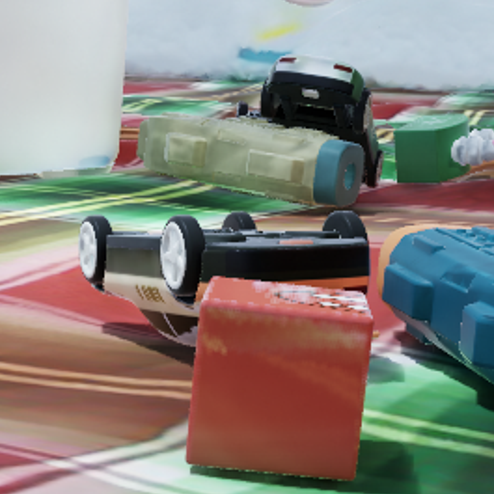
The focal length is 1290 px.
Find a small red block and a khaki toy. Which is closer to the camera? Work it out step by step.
Small red block: pixel (256, 403), depth ≈ 12.9 cm
Khaki toy: pixel (317, 174), depth ≈ 31.7 cm
Depths: 12.9 < 31.7
Answer: small red block
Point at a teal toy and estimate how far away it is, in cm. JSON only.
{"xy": [481, 306], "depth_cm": 16.7}
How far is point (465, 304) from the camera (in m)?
0.173
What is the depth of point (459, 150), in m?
0.400
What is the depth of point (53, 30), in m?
0.353
